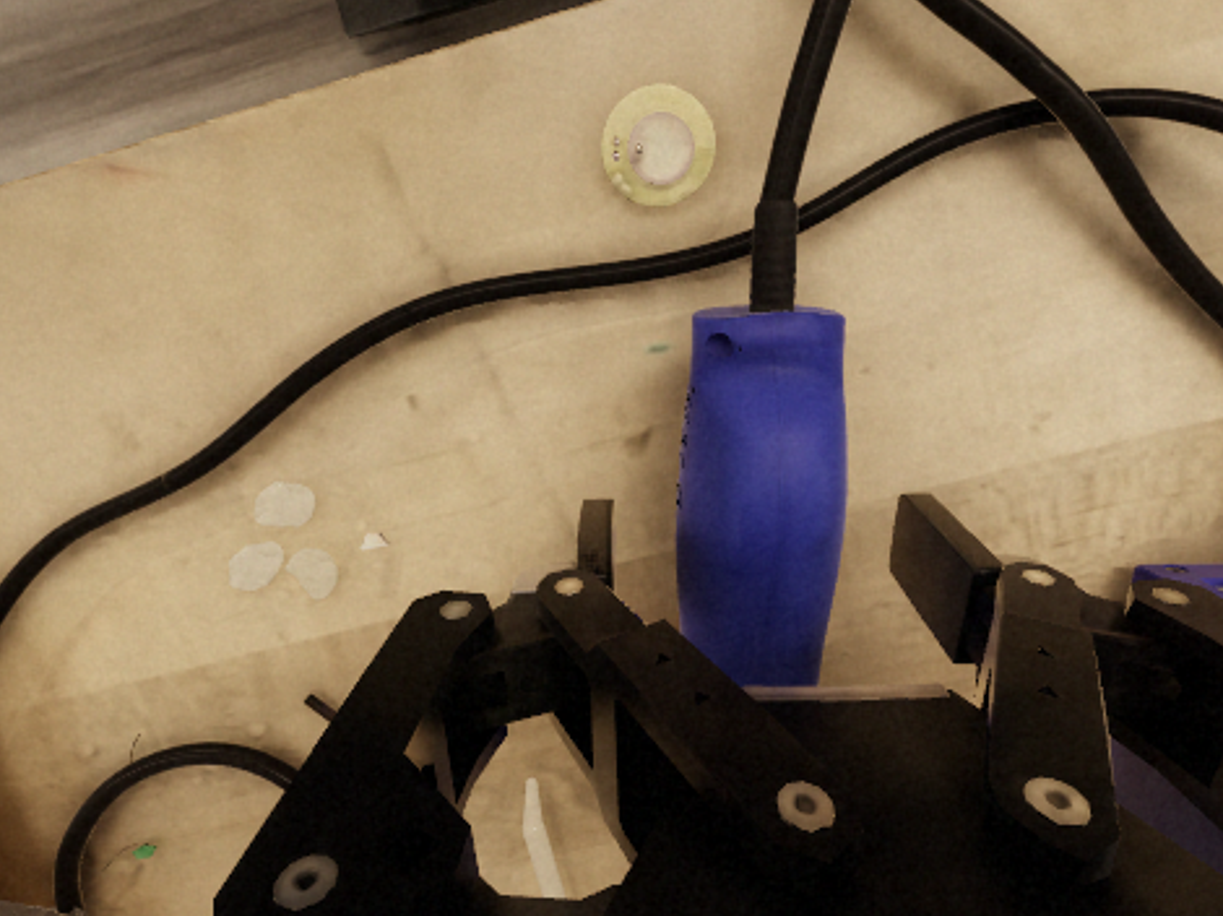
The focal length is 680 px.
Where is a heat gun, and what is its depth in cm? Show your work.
Location: (781, 459)
Opposite edges: (681, 443), (847, 443)
Size in the image = 847 - 681 = 166 px
True size: about 3.4 cm
Distance = focal length * true size / size in the image = 680 * 3.4 / 166 = 13.9 cm
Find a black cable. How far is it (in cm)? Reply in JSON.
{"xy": [1146, 225], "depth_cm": 15.8}
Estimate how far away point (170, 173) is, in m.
0.168
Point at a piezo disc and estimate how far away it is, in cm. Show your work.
Location: (659, 157)
Opposite edges: (616, 187), (699, 104)
Size in the image = sqrt((699 - 616)^2 + (187 - 104)^2) = 117 px
True size: about 2.7 cm
Distance = focal length * true size / size in the image = 680 * 2.7 / 117 = 15.7 cm
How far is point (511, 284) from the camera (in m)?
0.167
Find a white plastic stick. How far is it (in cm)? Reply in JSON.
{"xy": [539, 839], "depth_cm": 21.1}
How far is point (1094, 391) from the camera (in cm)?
17.9
